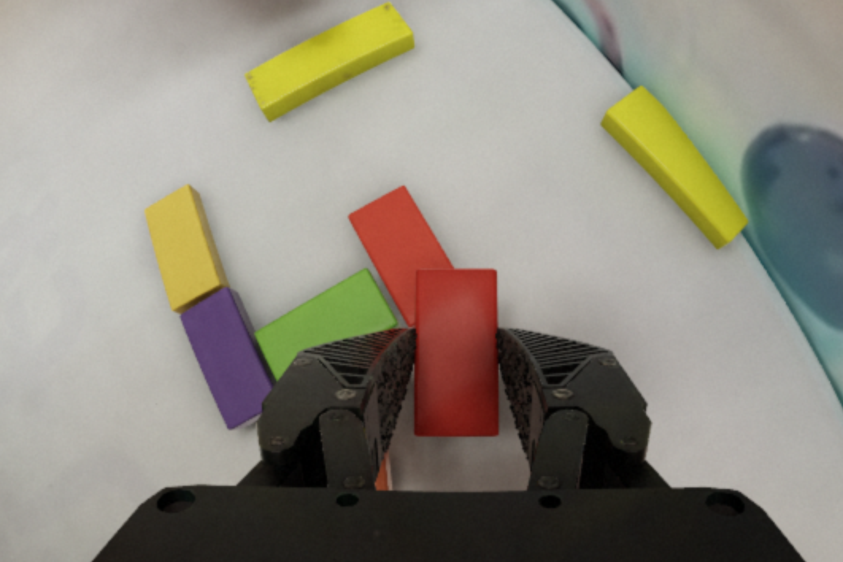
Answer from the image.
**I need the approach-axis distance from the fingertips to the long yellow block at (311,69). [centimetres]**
9.4 centimetres

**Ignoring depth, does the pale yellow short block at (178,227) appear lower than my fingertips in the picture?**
Nope

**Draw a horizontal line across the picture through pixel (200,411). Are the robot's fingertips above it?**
Yep

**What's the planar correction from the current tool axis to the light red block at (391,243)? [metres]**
Left: 0.029 metres, then up: 0.030 metres

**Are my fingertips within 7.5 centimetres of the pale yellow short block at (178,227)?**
Nope

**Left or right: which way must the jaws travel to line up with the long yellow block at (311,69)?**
Left

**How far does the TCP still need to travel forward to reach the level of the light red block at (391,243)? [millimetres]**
49 millimetres

